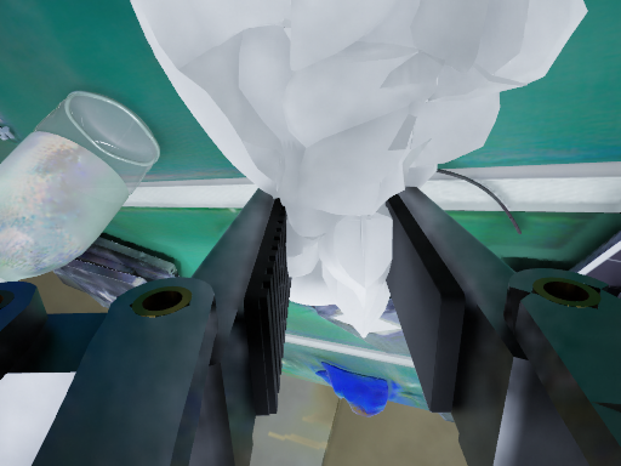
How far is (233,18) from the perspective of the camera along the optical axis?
69 mm

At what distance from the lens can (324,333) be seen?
69.7 cm

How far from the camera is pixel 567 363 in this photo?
0.031m

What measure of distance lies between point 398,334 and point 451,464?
1269 mm

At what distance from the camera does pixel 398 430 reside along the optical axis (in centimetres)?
162.2

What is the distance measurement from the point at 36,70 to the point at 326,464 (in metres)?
1.726

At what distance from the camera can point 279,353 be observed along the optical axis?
6.7cm

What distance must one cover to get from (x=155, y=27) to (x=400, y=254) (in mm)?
59

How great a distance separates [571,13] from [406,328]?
0.056m

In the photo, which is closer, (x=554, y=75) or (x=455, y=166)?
(x=554, y=75)

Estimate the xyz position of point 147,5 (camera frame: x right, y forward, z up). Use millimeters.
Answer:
(-26, 65, 36)

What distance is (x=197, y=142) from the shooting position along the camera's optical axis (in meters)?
0.354

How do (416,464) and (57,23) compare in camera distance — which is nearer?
(57,23)

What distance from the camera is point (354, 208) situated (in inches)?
3.27

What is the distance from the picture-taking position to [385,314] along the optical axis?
47.0 centimetres

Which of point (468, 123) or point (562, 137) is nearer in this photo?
point (468, 123)

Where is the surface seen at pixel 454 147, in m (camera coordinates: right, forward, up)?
(0.028, 0.079, 0.017)
